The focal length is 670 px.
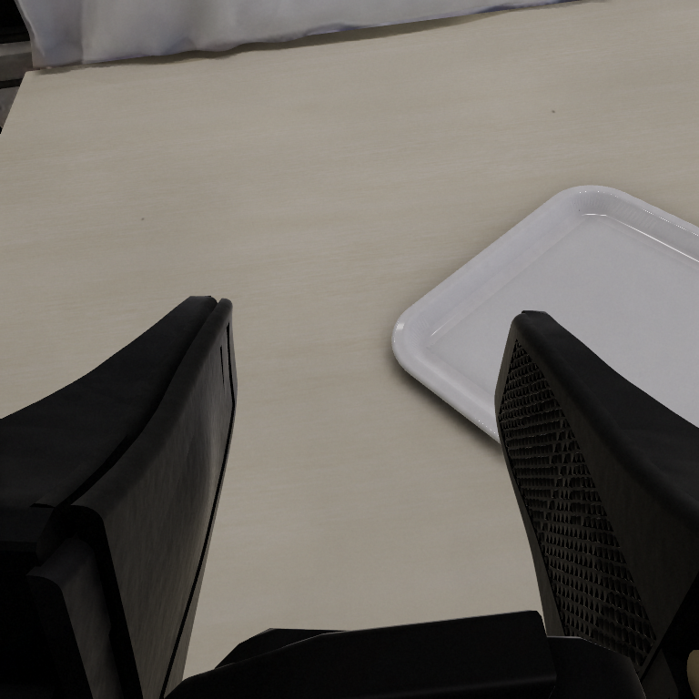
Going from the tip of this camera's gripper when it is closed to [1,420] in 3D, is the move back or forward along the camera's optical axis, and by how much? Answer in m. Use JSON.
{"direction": "back", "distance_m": 0.050}

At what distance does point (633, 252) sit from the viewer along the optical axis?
1.309 ft

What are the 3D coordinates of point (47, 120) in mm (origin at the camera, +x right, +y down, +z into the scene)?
(-250, -189, 554)

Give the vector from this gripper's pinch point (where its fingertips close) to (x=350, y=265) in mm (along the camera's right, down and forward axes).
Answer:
(-2, -52, 292)

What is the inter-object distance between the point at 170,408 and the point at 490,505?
25.2cm

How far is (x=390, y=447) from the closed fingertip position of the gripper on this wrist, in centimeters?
21.4

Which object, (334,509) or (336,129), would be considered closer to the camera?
(334,509)

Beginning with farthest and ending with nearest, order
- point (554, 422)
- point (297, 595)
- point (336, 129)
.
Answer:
point (336, 129) → point (297, 595) → point (554, 422)

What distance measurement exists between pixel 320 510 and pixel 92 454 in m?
0.26

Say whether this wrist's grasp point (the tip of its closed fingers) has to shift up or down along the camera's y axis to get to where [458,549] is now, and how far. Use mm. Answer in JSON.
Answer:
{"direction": "down", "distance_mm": 89}

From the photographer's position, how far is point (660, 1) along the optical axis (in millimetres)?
598

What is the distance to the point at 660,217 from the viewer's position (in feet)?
1.32

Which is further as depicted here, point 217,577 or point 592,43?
point 592,43

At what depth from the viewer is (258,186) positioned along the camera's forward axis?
475 millimetres

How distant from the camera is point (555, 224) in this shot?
0.42 meters

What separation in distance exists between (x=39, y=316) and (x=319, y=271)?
174mm

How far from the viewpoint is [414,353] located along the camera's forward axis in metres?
0.35

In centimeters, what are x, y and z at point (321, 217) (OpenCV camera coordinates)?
(-1.9, -8.8, 44.8)

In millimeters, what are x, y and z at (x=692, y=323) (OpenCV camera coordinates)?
(184, -14, 360)

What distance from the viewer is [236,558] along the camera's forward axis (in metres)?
0.30

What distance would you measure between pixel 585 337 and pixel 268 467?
0.596 feet

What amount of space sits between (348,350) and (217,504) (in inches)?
10.51

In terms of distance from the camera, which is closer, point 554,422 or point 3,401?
point 554,422

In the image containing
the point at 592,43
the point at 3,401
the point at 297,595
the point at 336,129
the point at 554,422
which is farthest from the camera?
the point at 592,43

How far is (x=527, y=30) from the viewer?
584 millimetres

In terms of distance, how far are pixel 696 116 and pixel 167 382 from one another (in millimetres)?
512

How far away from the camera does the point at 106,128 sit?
21.22 inches
